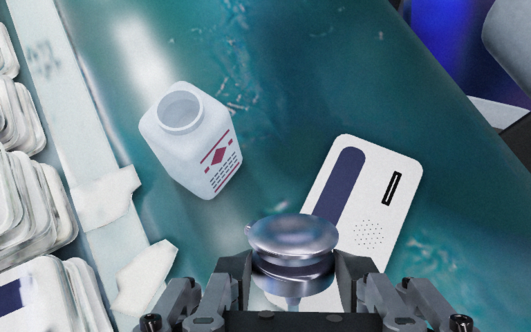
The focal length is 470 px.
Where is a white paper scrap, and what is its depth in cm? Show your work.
Pixel: (133, 295)
Edge pixels: (117, 311), (162, 240)
Size in the image = sqrt((162 - 117)^2 + (311 - 240)^2) = 84 px
Actual size ≈ 6.5 cm
Depth = focal length * actual size / size in the image = 470 * 6.5 / 84 = 36.4 cm
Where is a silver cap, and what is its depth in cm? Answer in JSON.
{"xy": [282, 257], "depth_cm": 20.1}
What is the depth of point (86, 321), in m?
0.35
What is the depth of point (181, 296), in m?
0.14
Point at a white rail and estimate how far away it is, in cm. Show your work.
Pixel: (72, 116)
Edge pixels: (38, 94), (83, 79)
Size in the image = sqrt((83 - 38)^2 + (94 - 79)^2) = 47 px
Actual size ≈ 4.6 cm
Depth = focal length * actual size / size in the image = 470 * 4.6 / 47 = 46.0 cm
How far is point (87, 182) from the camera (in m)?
0.41
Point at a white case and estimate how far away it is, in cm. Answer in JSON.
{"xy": [100, 310], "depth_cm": 36.1}
